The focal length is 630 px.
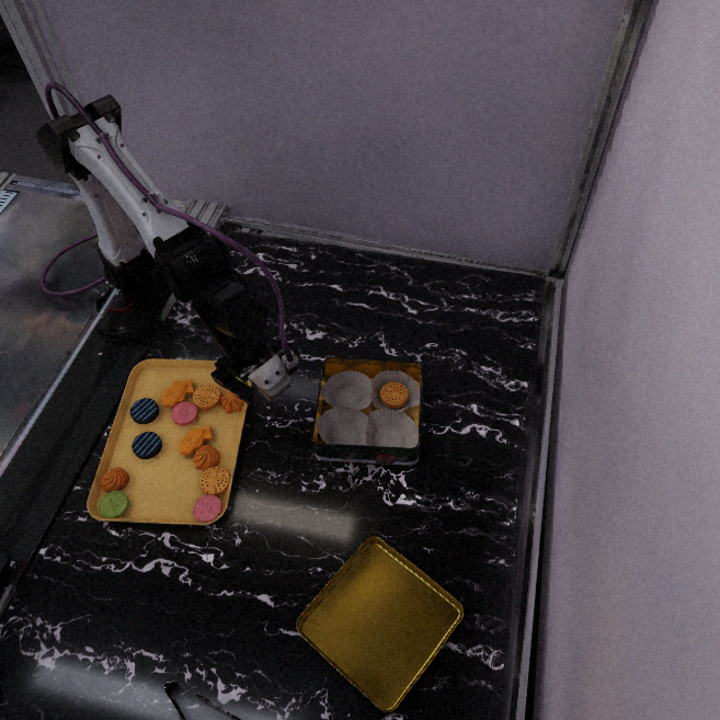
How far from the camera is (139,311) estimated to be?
3.929 ft

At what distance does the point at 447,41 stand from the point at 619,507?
0.768 m

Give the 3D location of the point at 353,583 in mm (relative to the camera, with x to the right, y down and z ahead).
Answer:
(-9, 324, 908)

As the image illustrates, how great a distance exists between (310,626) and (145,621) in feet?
0.769

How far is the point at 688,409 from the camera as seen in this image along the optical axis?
0.491m

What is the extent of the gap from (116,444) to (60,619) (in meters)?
0.279

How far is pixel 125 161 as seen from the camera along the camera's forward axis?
2.719ft

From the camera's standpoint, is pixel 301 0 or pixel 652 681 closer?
pixel 652 681

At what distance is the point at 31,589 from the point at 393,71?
0.993 meters

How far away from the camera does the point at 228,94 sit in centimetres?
119.5

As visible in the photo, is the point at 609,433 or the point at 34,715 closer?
the point at 609,433

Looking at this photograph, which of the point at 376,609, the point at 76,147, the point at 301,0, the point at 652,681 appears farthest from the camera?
the point at 301,0

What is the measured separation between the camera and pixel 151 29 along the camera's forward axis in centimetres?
112.9

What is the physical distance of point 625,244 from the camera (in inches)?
31.86

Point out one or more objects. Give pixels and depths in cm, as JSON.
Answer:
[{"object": "yellow tray", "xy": [170, 472], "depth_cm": 102.3}, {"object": "square box lid", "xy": [385, 593], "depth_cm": 89.9}, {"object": "paper cup", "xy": [346, 392], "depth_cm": 110.3}]

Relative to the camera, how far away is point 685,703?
1.343ft

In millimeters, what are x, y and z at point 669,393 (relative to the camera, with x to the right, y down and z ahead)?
(270, 30, 544)

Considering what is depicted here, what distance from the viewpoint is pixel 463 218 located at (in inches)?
50.36
